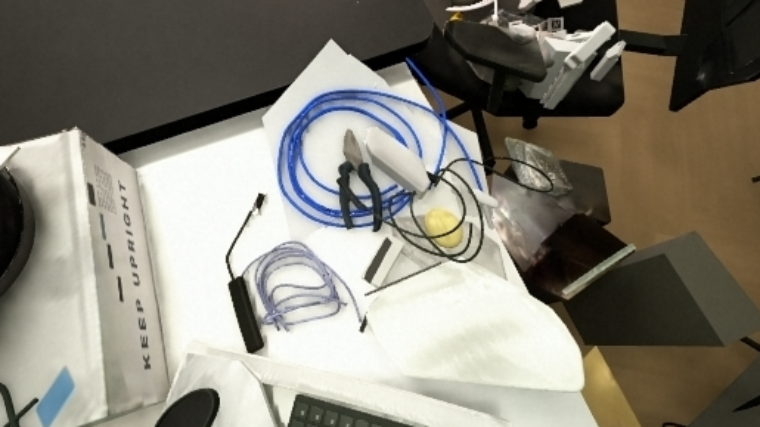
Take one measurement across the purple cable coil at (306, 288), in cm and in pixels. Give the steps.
True size ~ 10.6 cm
Edge pixels: (264, 308), (338, 274)
Size in pixels = sqrt((338 - 264)**2 + (308 - 274)**2) = 81 px
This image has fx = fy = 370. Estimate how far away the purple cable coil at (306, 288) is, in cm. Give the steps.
Distance = focal length * true size / size in pixels = 370 * 10.6 / 81 = 48.4 cm
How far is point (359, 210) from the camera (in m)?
0.544
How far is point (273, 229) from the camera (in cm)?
53.7
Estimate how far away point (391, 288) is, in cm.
46.8
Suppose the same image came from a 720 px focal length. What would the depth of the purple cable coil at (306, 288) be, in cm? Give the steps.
Distance = focal length * true size / size in pixels = 720 * 10.6 / 81 = 94.2 cm
